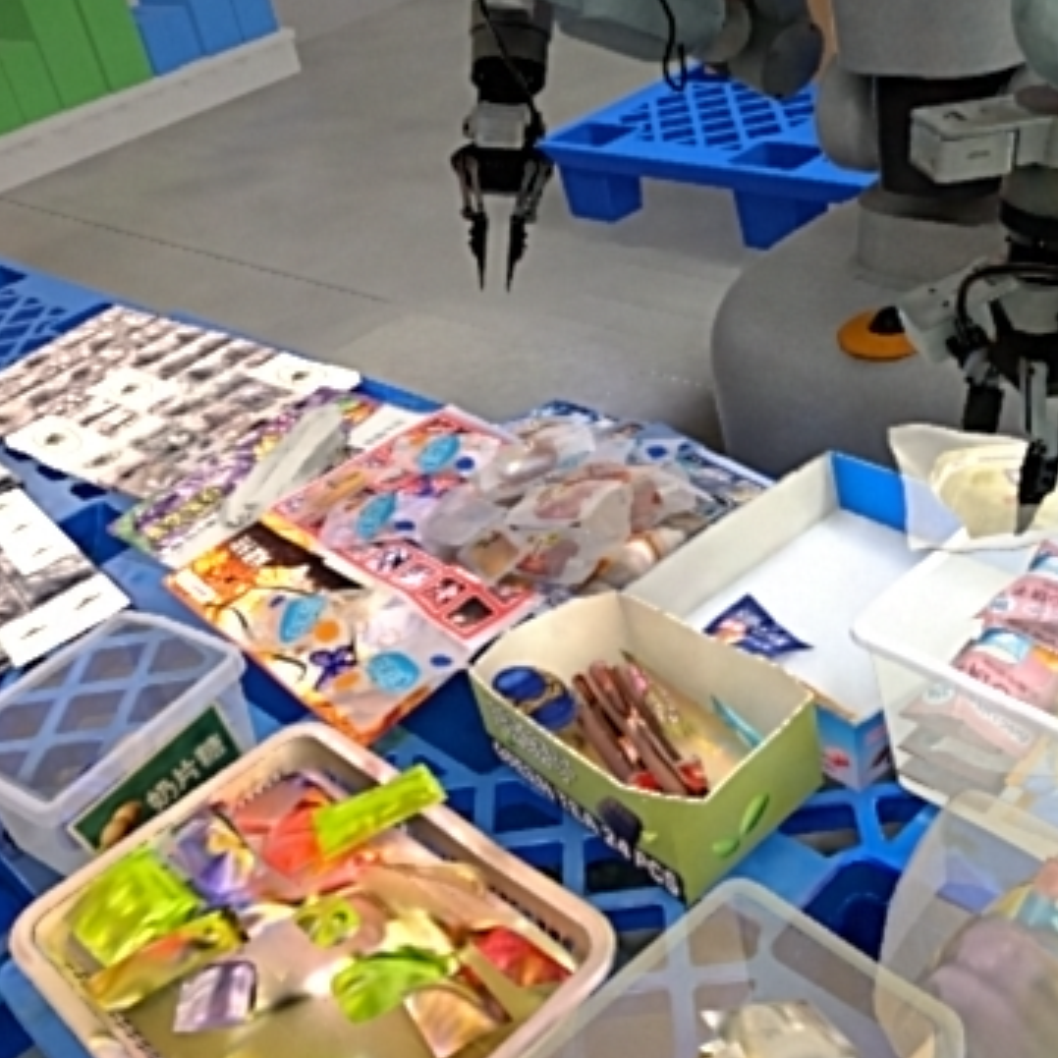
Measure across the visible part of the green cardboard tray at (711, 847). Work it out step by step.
Actual span ~ 25.3 cm
Edges: (526, 622), (780, 824)
Span in pixels = sqrt((780 - 526)**2 + (824 - 622)**2) = 325 px
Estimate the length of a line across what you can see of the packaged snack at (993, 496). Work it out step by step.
Actual span ~ 7.3 cm
Edges: (993, 436), (993, 547)
Span in pixels = 547 - 436 = 111 px
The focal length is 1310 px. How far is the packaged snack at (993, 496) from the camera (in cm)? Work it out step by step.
Distance from the camera = focal length * actual span / span in pixels = 1310 * 7.3 / 111 = 86.2 cm
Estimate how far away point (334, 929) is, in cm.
80.6
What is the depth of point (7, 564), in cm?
141.1
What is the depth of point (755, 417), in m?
1.312
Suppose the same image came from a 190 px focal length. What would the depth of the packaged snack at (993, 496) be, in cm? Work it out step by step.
Distance from the camera = focal length * actual span / span in pixels = 190 * 7.3 / 111 = 12.5 cm
